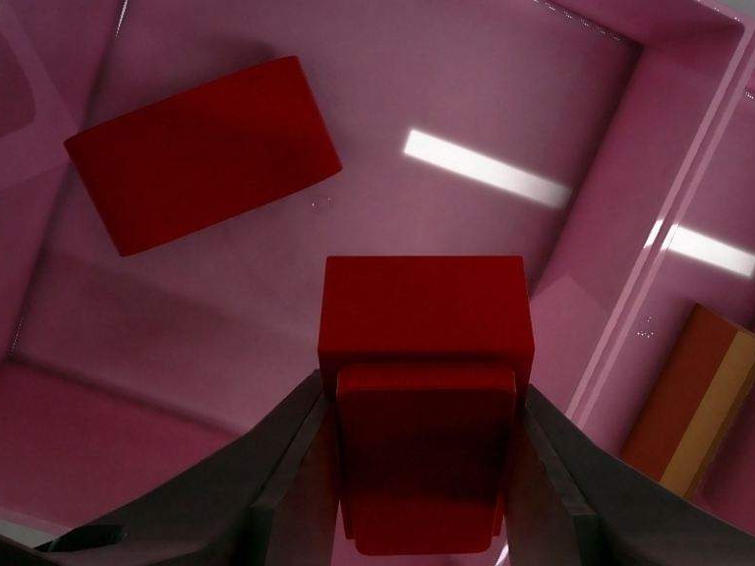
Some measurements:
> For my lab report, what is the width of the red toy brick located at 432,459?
3.1 cm
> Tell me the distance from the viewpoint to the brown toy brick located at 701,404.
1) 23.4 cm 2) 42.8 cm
1)
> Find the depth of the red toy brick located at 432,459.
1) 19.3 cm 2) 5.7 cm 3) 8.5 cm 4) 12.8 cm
4)
